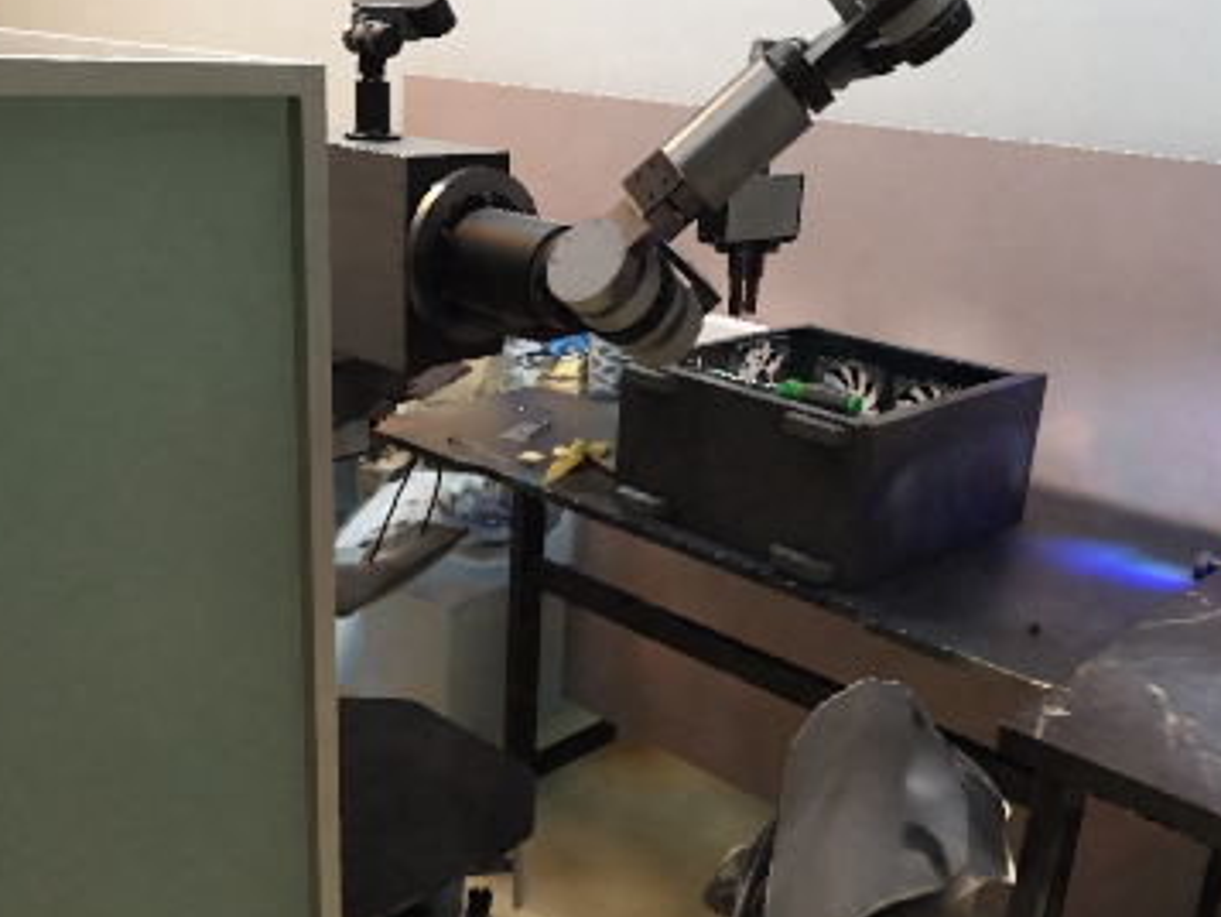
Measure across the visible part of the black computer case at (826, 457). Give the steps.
Physical size ~ 57.4 cm
Edges: (619, 412), (1025, 502)
Size in the image = sqrt((1025 - 619)**2 + (502 - 412)**2) = 416 px
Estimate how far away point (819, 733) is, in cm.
136.2
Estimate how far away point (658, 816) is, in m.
2.453
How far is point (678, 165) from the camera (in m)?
1.280
